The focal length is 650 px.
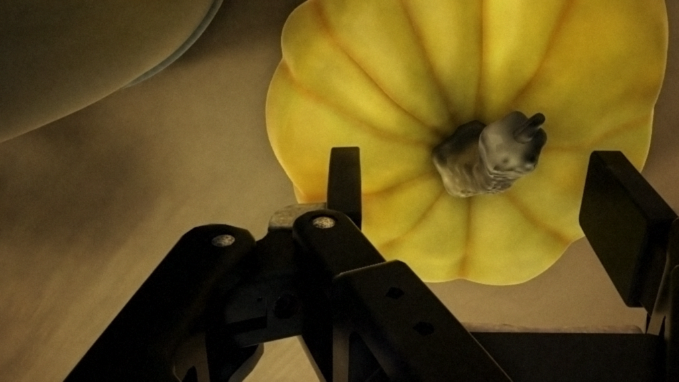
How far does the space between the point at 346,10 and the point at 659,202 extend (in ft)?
0.312

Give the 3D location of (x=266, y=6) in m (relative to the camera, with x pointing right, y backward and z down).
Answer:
(-0.027, -0.241, -0.068)

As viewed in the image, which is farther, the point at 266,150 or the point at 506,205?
the point at 266,150

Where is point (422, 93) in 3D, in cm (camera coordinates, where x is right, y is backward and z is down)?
(2.3, -18.1, -2.7)

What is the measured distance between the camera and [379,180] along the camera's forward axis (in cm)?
19.6

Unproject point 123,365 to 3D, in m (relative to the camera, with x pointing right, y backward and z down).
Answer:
(-0.029, -0.088, 0.024)

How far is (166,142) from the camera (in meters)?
0.270

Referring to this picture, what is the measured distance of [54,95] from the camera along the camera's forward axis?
0.459 ft

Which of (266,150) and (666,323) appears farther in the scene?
(266,150)

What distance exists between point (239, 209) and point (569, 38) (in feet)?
0.521

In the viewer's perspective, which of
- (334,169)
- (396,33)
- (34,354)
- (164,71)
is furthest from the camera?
(34,354)

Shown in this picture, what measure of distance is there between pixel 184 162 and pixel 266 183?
0.036 meters

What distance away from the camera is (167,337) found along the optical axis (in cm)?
9.3

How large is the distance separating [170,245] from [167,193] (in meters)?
0.027

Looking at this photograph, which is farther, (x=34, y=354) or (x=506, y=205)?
(x=34, y=354)

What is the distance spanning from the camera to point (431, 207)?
0.204m

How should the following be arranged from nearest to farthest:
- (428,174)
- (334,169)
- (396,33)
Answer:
(334,169), (396,33), (428,174)

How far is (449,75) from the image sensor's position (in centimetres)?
17.8

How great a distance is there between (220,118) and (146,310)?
0.567 ft

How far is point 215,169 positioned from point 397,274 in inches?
7.38

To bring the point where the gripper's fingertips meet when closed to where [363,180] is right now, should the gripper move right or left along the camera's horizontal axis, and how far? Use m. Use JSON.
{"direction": "left", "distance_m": 0.027}

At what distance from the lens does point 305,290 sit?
0.121 meters

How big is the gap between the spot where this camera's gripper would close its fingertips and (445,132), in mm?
27

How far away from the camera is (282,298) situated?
12.4 cm

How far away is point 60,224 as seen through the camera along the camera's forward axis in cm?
29.2

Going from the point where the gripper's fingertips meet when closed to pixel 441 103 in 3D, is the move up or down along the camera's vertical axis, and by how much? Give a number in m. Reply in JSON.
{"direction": "up", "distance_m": 0.021}

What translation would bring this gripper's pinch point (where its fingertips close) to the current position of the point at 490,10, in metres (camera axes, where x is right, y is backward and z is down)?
(0.007, -0.005, -0.044)
